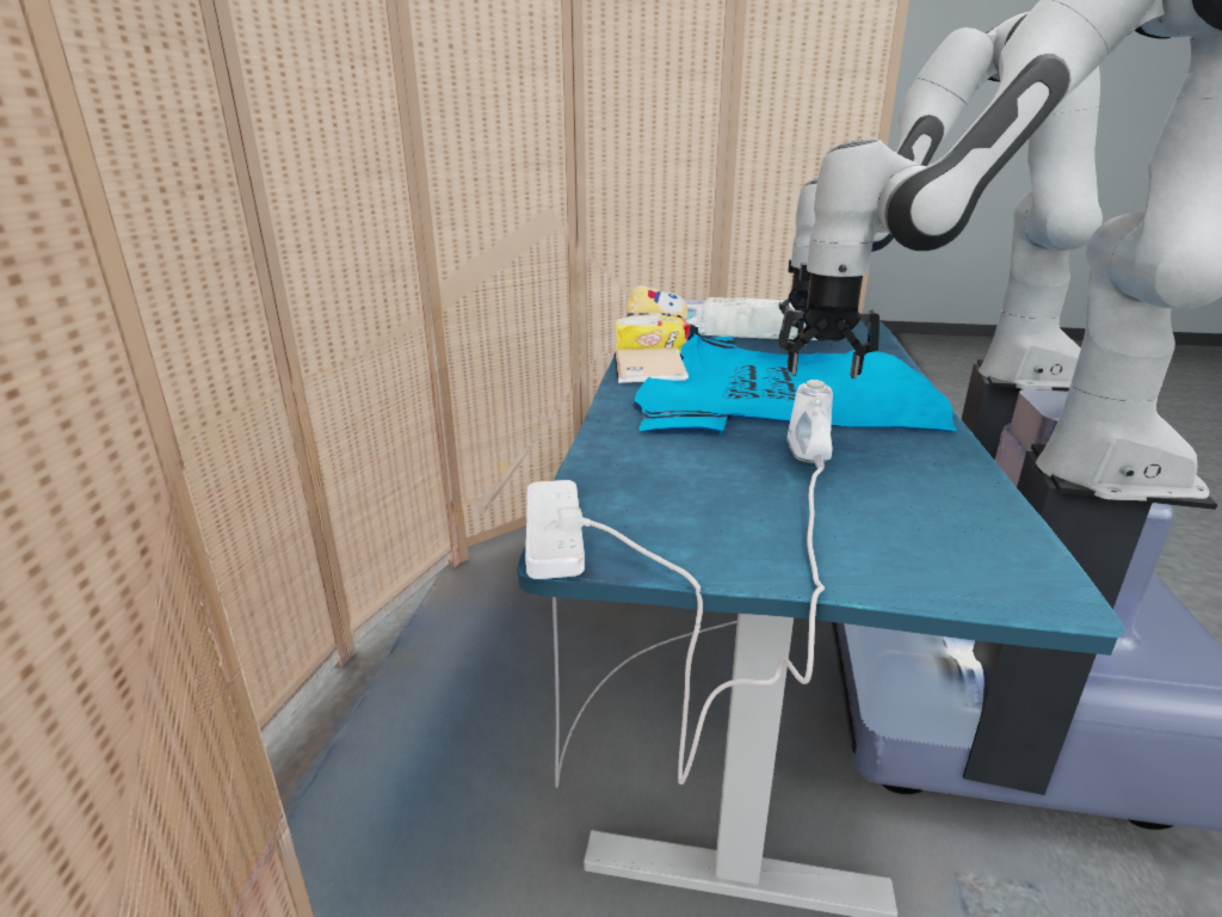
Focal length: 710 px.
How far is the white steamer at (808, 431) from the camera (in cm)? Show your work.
Physical size ≈ 12.5 cm
Endpoints: (808, 461), (810, 388)
Size in pixels = √((810 - 808)² + (461 - 388)²) = 73 px
Distance from the camera = focal length × physical size / size in pixels = 710 × 12.5 / 73 = 121.6 cm
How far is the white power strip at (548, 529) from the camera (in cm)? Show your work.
Physical size ≈ 7.1 cm
Endpoints: (526, 529), (581, 529)
Size in pixels = 581 - 526 = 55 px
Distance from the camera = focal length × physical size / size in pixels = 710 × 7.1 / 55 = 91.7 cm
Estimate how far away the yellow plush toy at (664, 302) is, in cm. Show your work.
Physical size ≈ 16.0 cm
Endpoints: (628, 298), (687, 306)
Size in pixels = √((687 - 628)² + (306 - 298)²) = 60 px
Distance from the camera = focal length × physical size / size in pixels = 710 × 16.0 / 60 = 189.3 cm
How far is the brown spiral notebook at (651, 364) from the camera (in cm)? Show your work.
Physical size ≈ 15.3 cm
Endpoints: (615, 366), (683, 363)
Size in pixels = √((683 - 615)² + (366 - 363)²) = 68 px
Distance from the camera = focal length × physical size / size in pixels = 710 × 15.3 / 68 = 159.8 cm
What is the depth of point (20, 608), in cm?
57.0
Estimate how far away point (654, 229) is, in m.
2.245
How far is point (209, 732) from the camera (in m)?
0.820
